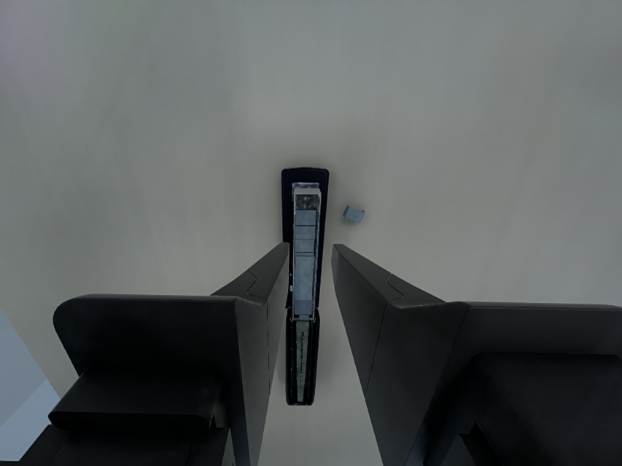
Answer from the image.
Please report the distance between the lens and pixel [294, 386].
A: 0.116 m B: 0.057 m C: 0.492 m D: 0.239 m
D

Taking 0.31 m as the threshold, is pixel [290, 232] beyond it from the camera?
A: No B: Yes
A

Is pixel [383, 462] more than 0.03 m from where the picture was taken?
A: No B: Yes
B

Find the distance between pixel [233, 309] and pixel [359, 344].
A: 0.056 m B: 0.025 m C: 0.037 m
A

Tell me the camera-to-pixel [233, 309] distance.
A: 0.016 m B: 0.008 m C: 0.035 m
C

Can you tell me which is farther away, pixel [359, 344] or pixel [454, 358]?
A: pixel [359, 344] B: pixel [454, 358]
A

